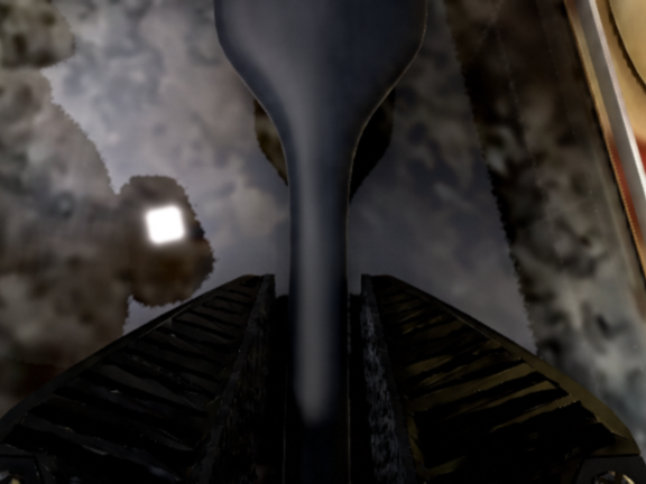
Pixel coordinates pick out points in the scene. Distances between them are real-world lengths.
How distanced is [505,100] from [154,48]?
0.289 feet

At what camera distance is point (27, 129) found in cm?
15.2

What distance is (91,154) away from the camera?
0.151 metres

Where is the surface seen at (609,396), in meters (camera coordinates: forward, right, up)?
(0.142, 0.066, -0.036)

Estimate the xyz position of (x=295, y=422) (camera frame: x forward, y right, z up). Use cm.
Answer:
(10.7, -0.5, -3.1)

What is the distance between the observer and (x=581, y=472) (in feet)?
0.214

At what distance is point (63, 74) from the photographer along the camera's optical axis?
154 mm

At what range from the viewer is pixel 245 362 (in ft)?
0.269

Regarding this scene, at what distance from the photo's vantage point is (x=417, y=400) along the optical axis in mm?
75

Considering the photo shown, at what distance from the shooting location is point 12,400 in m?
0.144

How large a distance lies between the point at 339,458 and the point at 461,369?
36 mm

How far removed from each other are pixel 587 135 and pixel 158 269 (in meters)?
0.109

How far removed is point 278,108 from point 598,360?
0.307 feet

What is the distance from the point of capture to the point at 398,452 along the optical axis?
69 millimetres

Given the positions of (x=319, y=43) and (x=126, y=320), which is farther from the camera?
(x=126, y=320)

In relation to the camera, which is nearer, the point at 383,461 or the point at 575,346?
the point at 383,461

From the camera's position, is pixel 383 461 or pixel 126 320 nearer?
pixel 383 461
